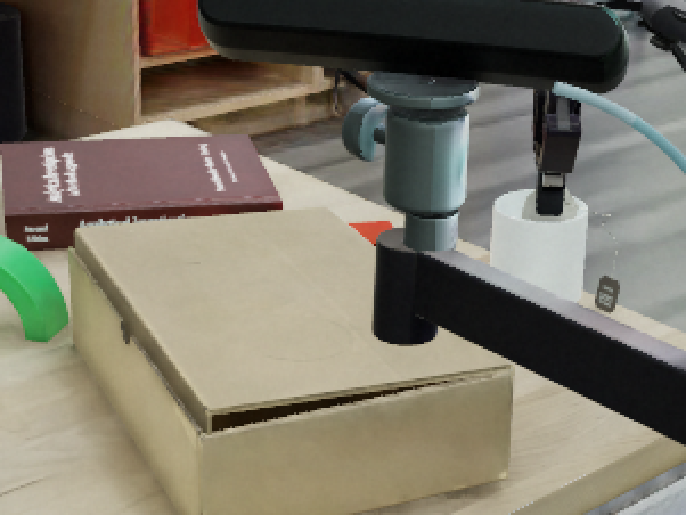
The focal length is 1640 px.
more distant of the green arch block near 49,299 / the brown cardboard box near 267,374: the green arch block
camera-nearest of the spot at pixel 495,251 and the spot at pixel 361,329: the spot at pixel 361,329
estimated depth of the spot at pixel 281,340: 108 centimetres
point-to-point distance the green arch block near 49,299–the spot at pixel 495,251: 36 centimetres
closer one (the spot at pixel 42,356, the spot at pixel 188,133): the spot at pixel 42,356
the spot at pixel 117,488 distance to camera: 109 centimetres
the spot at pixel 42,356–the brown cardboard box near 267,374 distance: 30 centimetres
